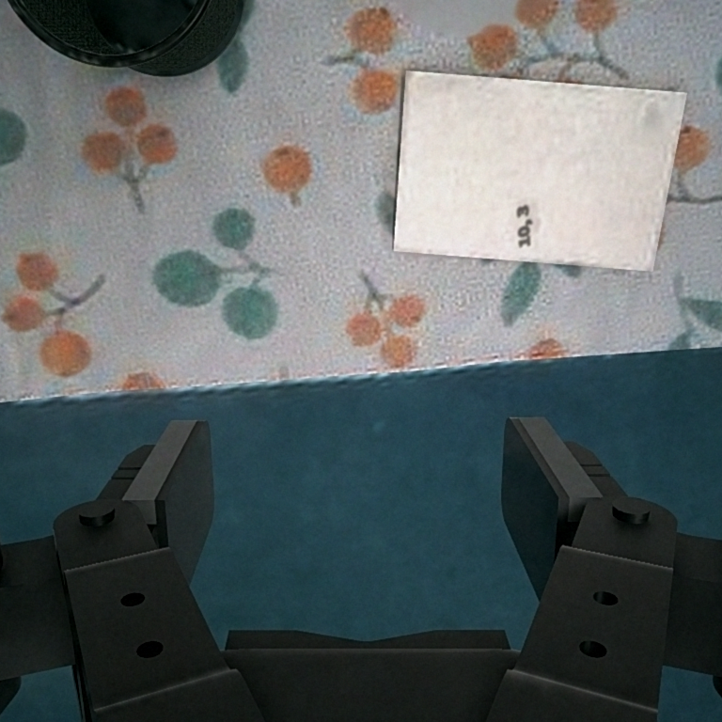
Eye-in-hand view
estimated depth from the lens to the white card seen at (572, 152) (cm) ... 40
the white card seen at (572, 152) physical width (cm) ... 9
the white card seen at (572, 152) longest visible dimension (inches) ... 6
